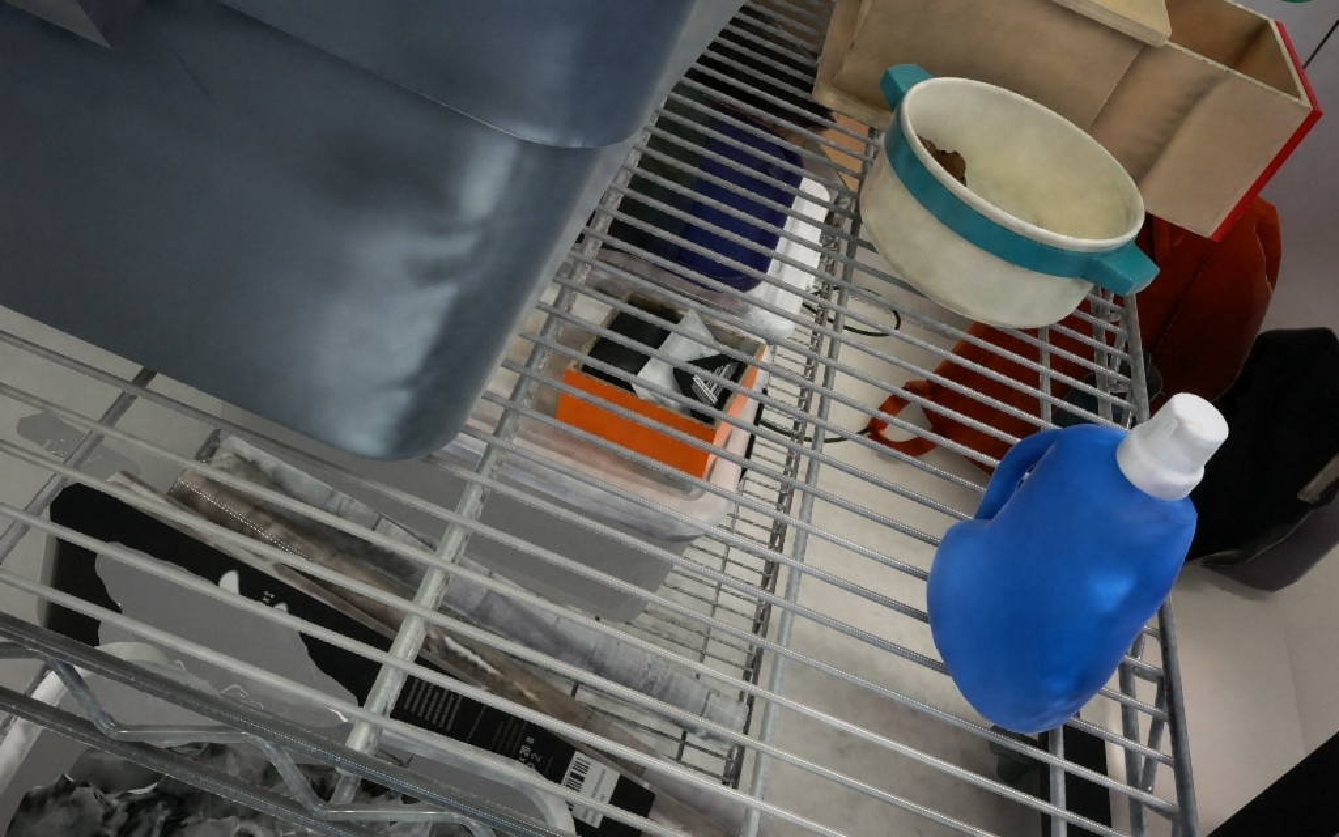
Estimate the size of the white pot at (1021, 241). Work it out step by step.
Actual size ~ 12.4 cm
Opposite edges: (868, 172), (1133, 242)
Size in the image = sqrt((1133 - 868)**2 + (242 - 172)**2) = 274 px
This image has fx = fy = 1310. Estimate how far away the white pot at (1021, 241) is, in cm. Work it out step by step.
Depth = focal length * actual size / size in the image = 1310 * 12.4 / 274 = 59.3 cm
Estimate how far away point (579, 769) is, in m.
0.93
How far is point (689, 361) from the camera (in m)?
1.08
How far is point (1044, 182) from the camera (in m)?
0.67
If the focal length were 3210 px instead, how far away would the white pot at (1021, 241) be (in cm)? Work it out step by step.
Depth = focal length * actual size / size in the image = 3210 * 12.4 / 274 = 145.3 cm
